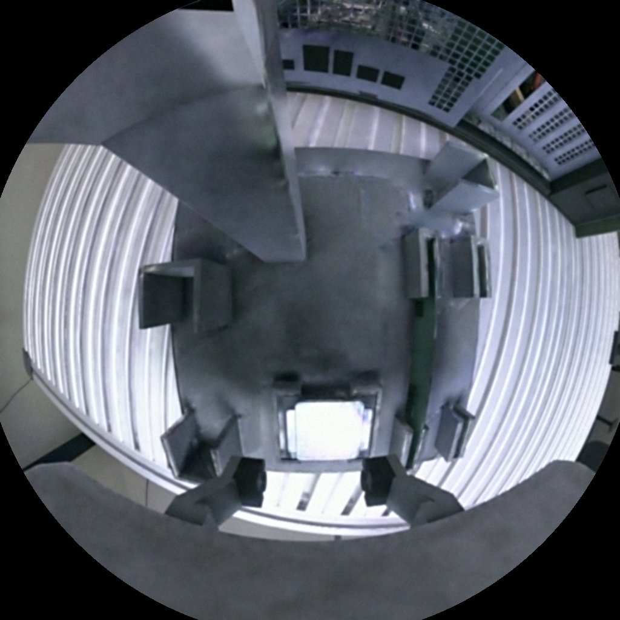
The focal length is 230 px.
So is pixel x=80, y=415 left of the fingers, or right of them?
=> left
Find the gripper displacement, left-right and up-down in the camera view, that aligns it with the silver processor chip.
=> right 0.3 cm and up 0.4 cm
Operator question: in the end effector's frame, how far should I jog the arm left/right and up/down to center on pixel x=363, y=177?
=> right 3.2 cm and up 15.2 cm
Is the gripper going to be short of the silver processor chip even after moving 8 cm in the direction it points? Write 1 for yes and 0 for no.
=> 0
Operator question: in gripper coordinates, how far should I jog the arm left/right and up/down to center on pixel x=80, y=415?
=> left 26.1 cm and down 5.0 cm
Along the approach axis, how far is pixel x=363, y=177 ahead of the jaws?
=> 4.4 cm
